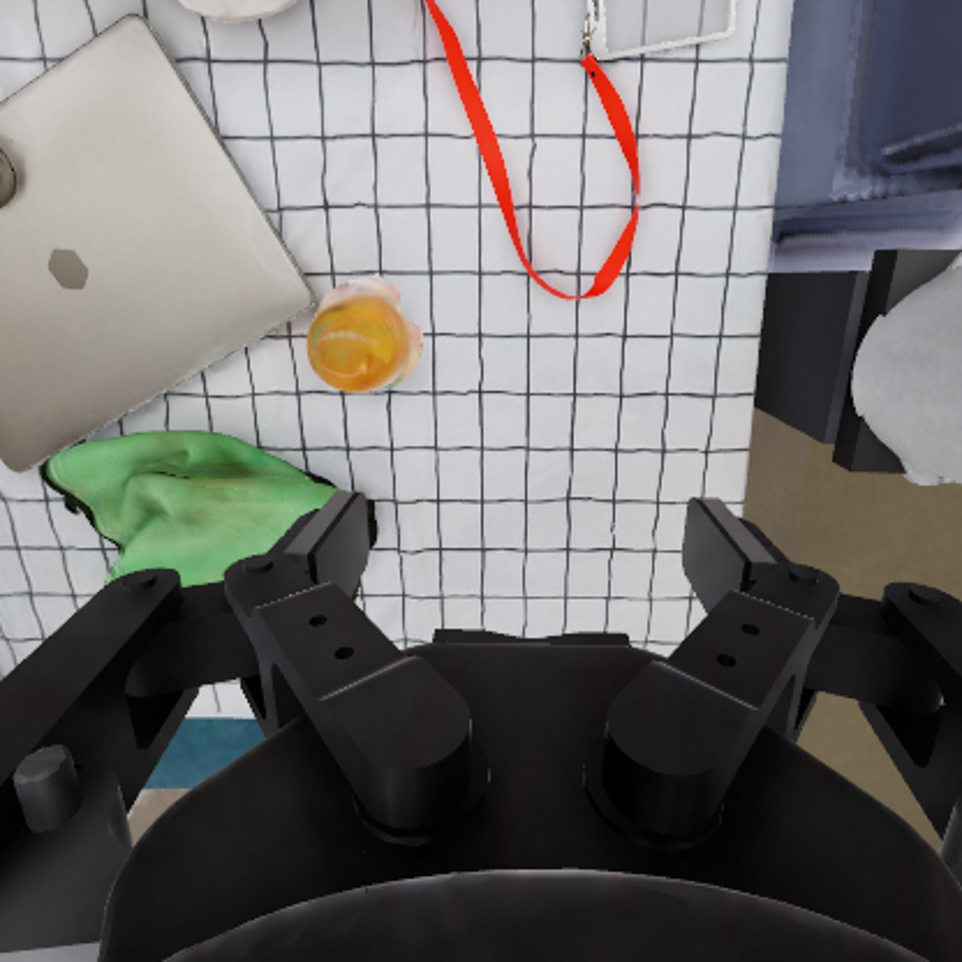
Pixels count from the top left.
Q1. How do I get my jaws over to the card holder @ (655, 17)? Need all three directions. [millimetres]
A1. right: 89 / up: 231 / forward: 295

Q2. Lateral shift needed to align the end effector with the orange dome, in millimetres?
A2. left: 116

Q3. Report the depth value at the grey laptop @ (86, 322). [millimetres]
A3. 421

